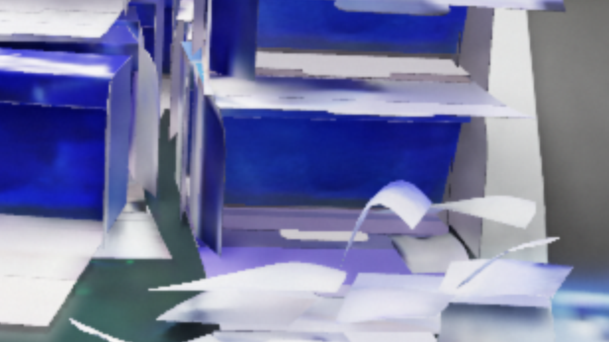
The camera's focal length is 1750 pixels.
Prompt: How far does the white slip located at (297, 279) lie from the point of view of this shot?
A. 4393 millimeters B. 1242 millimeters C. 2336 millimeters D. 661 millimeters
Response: D

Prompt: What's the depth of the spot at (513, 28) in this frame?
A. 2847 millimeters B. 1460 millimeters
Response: B

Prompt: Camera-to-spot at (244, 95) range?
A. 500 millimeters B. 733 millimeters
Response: B

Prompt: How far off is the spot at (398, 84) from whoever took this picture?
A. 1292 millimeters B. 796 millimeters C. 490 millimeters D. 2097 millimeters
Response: B

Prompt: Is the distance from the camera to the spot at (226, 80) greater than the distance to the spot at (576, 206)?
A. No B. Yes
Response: A

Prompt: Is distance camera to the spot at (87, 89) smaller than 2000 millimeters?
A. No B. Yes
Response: B

